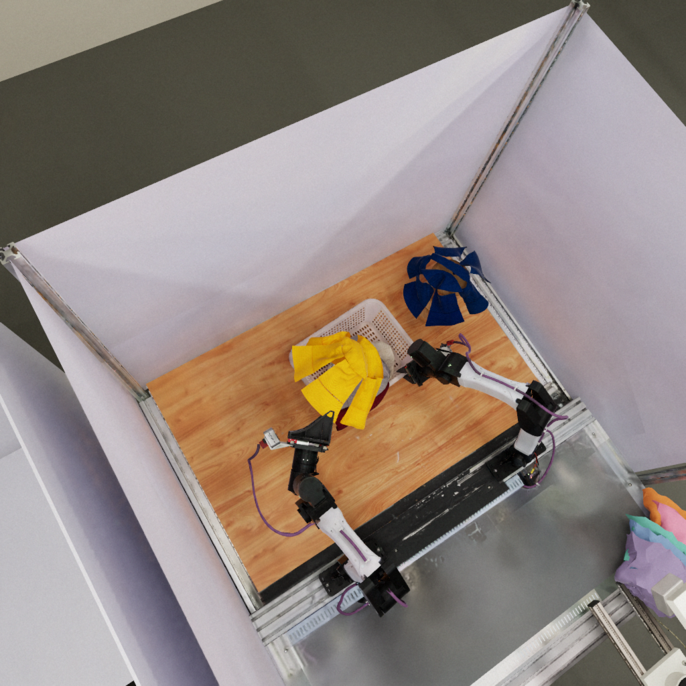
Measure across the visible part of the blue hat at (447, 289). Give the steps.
Physical span ≈ 24.2 cm
Endpoints: (447, 247), (447, 325)
Span in the image = 325 - 247 = 78 px
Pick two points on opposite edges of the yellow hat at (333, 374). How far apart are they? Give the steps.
Physical span ≈ 23.5 cm
Endpoints: (292, 360), (378, 389)
Span in the image = sqrt((378 - 292)^2 + (389 - 360)^2) = 91 px
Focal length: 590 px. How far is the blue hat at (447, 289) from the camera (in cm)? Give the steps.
Depth = focal length * physical span / span in the image = 590 * 24.2 / 78 = 183.1 cm
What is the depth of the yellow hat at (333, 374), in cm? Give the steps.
Depth = focal length * physical span / span in the image = 590 * 23.5 / 91 = 152.4 cm
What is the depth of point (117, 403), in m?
1.325
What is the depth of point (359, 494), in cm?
179.1
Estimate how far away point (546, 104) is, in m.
1.464
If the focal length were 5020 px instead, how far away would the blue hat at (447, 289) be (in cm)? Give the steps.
Depth = focal length * physical span / span in the image = 5020 * 24.2 / 78 = 1557.5 cm
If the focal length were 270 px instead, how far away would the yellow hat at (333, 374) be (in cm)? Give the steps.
Depth = focal length * physical span / span in the image = 270 * 23.5 / 91 = 69.7 cm
